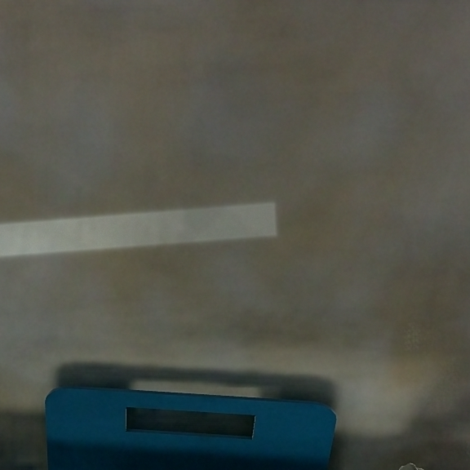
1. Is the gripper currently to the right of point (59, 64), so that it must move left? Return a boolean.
True
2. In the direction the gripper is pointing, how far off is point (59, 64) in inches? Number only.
1.0
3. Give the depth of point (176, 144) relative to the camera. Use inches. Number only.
4.6
